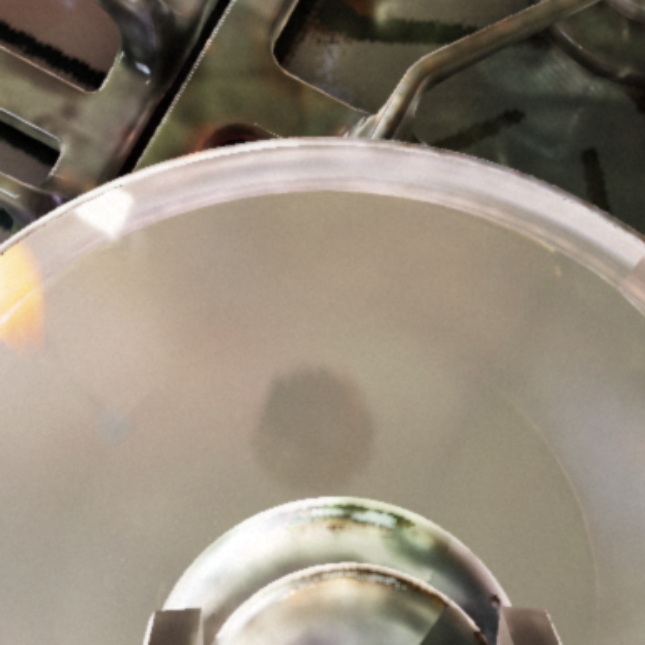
How much distance separates the camera from the spot at column 232, row 587, in metres? -> 0.149 m
Say how far the spot at column 322, row 2 is from the spot at column 574, row 49. Report lengths in metres. -> 0.084 m
How far is the spot at column 55, row 100 from where the picture was taken, in metres? -> 0.300 m
Based on this photo, what's the distance between the spot at column 440, row 615 and the spot at column 620, row 34, in metres? -> 0.256 m
Is the spot at column 129, row 100 more distant from the camera than 0.12 m? Answer yes or no. -> yes
